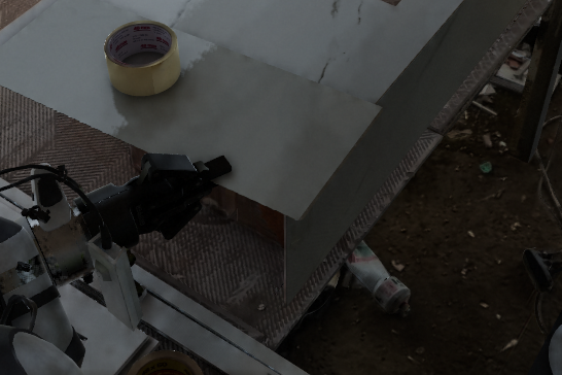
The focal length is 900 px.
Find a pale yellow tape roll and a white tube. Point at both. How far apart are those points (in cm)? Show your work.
Pale yellow tape roll: at (137, 33), depth ≈ 115.2 cm
White tube: at (378, 275), depth ≈ 230.7 cm
Gap across the image ≈ 70.3 cm
Depth gap = 230.7 − 115.2 = 115.5 cm
Total distance = √(gap across the image² + depth gap²) = √(70.3² + 115.5²) = 135.2 cm
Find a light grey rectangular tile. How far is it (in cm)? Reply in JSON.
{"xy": [296, 114], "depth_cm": 107.8}
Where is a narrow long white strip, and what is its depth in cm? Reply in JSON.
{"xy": [218, 326], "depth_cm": 123.3}
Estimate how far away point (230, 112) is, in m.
1.087
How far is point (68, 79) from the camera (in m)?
1.146
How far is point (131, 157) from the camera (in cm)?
145.9
